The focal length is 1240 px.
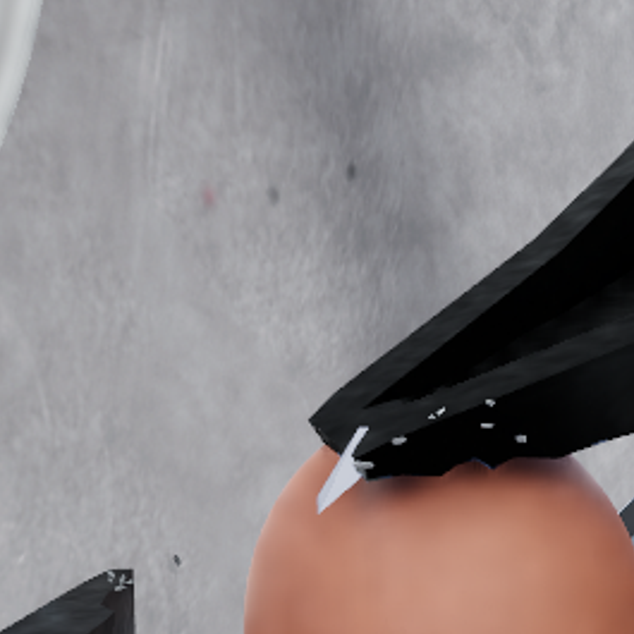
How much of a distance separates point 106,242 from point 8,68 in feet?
0.643

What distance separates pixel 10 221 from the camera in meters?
0.376

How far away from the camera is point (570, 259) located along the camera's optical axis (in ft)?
0.446

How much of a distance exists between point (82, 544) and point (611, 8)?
1.591 feet

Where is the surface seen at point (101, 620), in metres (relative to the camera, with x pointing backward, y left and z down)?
(-0.118, 0.020, 0.029)

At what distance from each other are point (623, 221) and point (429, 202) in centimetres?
42.3

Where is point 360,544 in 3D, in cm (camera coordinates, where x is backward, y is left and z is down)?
(-10.9, -0.4, 2.0)

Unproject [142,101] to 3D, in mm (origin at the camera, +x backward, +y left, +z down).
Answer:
(-421, 57, -70)

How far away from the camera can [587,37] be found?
0.700 m

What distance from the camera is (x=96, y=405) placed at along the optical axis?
0.400m

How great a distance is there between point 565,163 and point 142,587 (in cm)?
36.9

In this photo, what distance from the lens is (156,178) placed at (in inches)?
16.72

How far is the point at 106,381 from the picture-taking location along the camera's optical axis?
404 mm

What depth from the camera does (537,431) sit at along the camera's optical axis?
11.3cm

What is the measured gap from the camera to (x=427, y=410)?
0.368 ft

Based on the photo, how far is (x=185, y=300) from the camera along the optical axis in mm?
434
